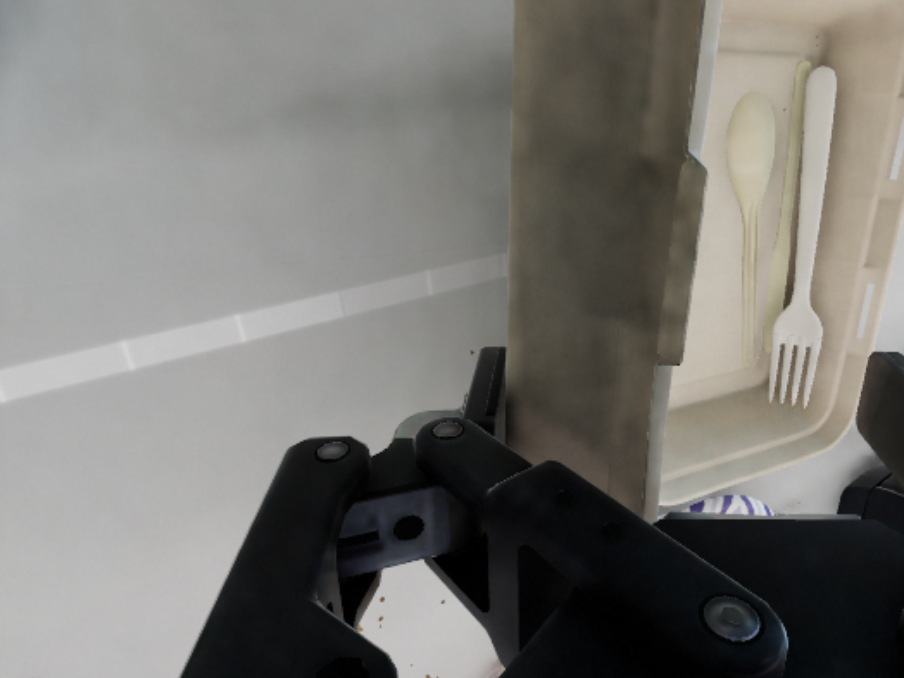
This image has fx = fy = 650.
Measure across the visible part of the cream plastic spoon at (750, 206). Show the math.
Physical size ≈ 14.9 cm
Endpoints: (750, 91), (750, 367)
Size in pixels = 367 − 91 = 276 px
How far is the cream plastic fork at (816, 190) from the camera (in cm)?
32.6
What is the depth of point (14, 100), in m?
0.177
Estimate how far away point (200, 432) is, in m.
0.229
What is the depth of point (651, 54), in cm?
9.7
